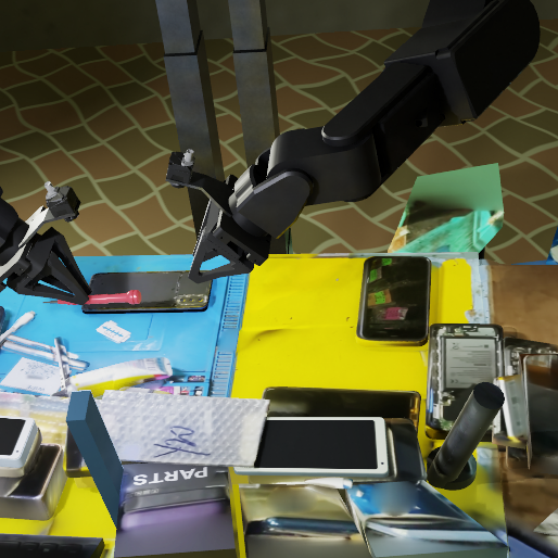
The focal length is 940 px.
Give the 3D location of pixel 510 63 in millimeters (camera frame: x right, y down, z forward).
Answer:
(256, -236, 1061)

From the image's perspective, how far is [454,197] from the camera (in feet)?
6.990

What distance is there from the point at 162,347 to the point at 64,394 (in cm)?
13.4

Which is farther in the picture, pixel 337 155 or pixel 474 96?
pixel 474 96

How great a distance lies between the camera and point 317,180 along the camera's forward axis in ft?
3.179

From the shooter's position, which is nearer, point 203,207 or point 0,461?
point 0,461

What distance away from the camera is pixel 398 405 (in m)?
1.031

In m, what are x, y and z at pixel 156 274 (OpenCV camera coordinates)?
(-0.160, -0.005, 1.243)

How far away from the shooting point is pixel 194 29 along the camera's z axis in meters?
1.311

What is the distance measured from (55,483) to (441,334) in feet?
1.530

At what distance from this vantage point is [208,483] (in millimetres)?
901

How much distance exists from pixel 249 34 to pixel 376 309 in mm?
413

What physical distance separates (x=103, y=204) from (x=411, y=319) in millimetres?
1758

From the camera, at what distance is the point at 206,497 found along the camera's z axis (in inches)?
34.89

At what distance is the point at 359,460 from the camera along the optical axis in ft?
2.991

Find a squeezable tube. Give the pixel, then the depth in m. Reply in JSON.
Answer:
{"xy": [134, 376], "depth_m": 1.089}

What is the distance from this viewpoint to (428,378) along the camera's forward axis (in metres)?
1.049

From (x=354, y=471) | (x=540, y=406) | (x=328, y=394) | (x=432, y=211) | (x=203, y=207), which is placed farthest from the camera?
(x=432, y=211)
